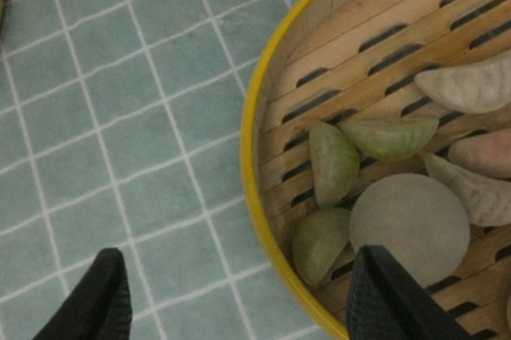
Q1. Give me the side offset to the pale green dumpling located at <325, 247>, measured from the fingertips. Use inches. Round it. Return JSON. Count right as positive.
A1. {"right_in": 2}

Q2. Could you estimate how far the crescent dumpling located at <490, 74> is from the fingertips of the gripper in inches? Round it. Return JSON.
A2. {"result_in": 7}

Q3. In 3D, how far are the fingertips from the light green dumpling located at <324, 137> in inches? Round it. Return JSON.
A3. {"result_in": 6}

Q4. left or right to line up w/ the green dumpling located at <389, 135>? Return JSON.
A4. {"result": "right"}

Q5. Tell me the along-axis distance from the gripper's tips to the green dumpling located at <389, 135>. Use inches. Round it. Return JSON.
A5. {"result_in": 5}

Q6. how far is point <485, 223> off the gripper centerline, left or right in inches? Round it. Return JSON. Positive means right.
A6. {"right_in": 5}

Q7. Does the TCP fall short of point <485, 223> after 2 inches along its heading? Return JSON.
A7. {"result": true}

